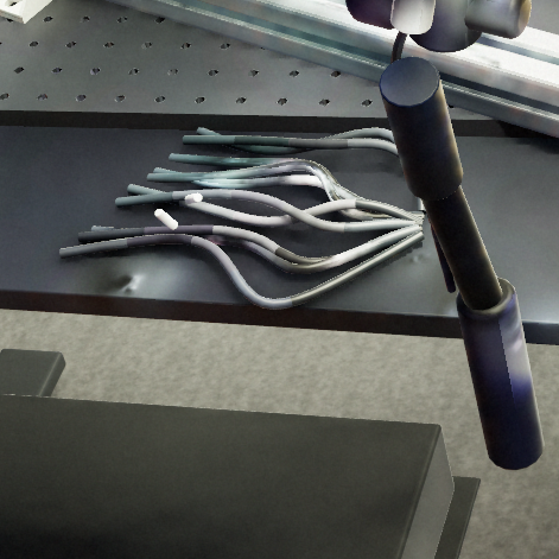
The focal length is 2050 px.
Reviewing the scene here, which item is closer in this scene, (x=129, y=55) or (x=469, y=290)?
(x=469, y=290)

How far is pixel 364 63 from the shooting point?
3.839 feet

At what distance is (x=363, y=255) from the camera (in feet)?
3.581

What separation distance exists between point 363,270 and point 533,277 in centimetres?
9.0

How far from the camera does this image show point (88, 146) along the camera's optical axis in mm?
1210

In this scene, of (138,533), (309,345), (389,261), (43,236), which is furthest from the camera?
(309,345)

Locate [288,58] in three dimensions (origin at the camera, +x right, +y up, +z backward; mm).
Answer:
(6, 130, -1211)

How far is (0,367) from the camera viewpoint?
214.1 cm

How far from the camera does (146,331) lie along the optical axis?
7.218 ft

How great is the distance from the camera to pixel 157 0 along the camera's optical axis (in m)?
1.257

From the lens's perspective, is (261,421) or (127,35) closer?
(127,35)

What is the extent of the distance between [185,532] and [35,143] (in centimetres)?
64.7

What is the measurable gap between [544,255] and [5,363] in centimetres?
116.5

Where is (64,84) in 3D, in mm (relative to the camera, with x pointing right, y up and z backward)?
(-129, 117, -1238)

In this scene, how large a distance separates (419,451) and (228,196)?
0.716m

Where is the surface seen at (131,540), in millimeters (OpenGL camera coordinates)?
(-130, -228, -1798)

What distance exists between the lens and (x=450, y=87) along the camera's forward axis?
1.137 metres

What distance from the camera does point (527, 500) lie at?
1916mm

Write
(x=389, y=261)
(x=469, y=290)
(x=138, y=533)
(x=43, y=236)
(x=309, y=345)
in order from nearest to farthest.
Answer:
(x=469, y=290), (x=389, y=261), (x=43, y=236), (x=138, y=533), (x=309, y=345)

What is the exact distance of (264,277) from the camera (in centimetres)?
109.5

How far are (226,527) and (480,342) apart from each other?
828 millimetres

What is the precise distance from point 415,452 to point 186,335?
0.449 metres

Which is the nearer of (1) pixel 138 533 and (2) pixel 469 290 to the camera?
(2) pixel 469 290
